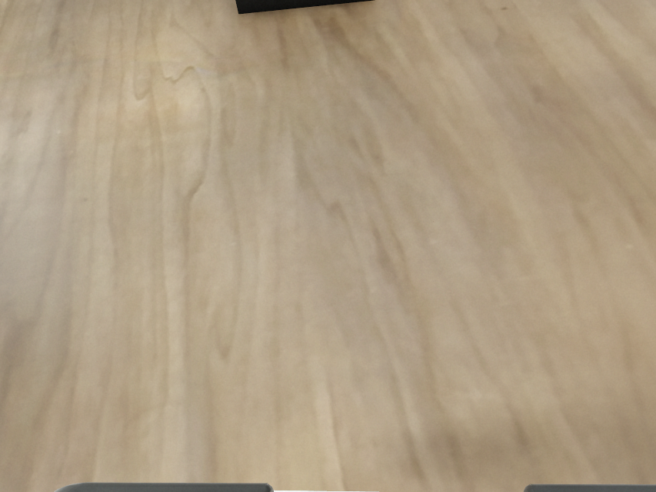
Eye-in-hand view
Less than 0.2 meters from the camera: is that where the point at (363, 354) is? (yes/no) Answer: No
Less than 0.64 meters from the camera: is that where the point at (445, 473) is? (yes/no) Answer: Yes
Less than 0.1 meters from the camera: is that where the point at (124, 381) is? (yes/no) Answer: No
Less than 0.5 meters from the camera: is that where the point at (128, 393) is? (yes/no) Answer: Yes
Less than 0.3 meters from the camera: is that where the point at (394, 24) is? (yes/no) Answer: No
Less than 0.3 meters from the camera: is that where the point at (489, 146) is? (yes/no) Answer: No
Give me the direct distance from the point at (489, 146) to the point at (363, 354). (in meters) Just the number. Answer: 0.170
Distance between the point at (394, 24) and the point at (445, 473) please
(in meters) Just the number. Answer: 0.355
